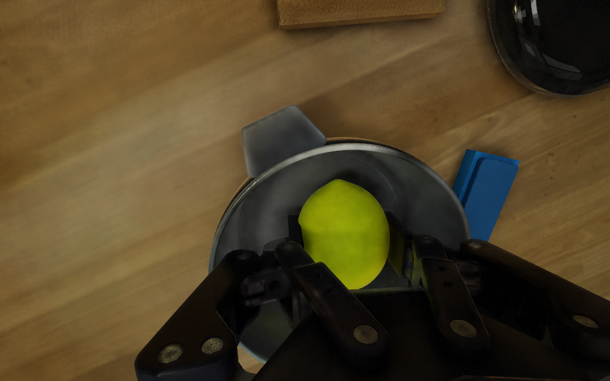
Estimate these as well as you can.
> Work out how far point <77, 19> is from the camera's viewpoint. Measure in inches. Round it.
6
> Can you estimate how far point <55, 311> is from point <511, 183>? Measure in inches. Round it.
12
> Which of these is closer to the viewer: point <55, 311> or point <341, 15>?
point <341, 15>
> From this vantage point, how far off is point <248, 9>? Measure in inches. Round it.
6
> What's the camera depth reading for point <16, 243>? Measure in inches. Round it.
7
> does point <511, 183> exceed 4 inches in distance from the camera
yep
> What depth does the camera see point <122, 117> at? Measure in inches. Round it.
6
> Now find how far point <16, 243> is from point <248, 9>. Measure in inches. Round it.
8
